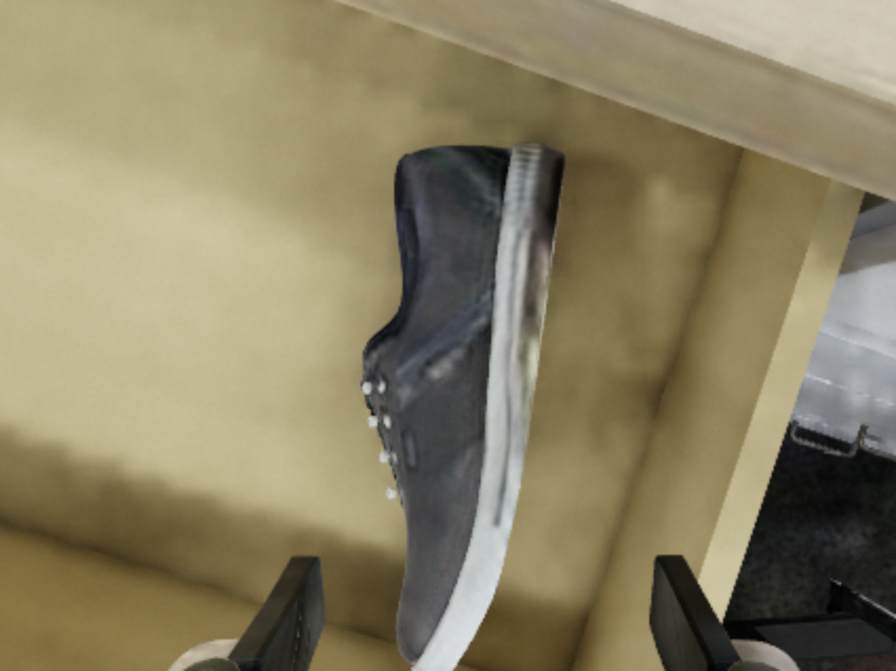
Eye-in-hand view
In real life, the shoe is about 0.220 m long.
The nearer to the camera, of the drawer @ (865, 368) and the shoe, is the shoe.
